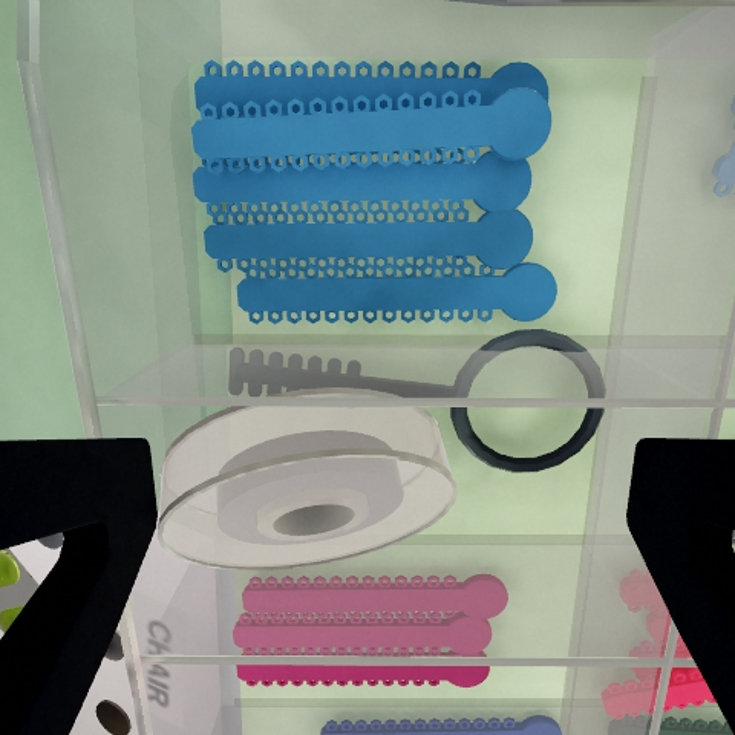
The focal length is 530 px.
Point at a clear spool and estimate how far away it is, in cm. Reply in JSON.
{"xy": [210, 484], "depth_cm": 7.1}
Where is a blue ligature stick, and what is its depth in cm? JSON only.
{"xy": [509, 242], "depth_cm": 9.5}
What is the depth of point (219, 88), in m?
0.09
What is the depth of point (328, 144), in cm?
8.8
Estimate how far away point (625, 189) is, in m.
0.10
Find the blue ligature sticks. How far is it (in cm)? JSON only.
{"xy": [331, 133], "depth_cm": 8.7}
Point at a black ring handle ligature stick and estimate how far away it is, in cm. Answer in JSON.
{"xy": [481, 452], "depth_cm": 10.6}
